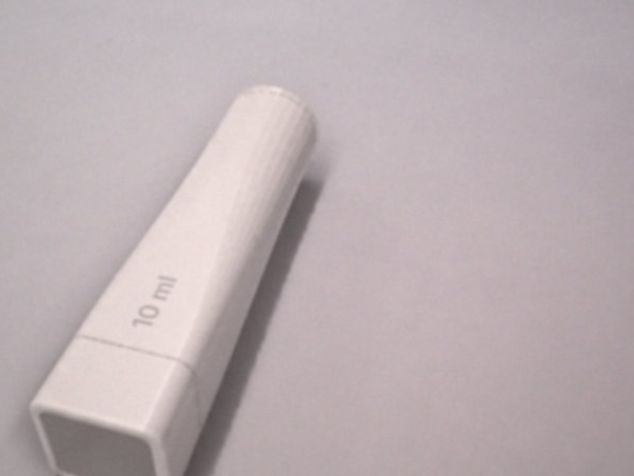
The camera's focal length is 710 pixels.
The z-distance from the camera to the white tube at (x=134, y=403) is 9 cm.
The z-distance from the camera to the point at (x=509, y=77) is 21 cm.
The z-distance from the camera to the point at (x=291, y=401) is 12 cm.
The z-distance from the camera to the point at (x=317, y=107) is 19 cm.
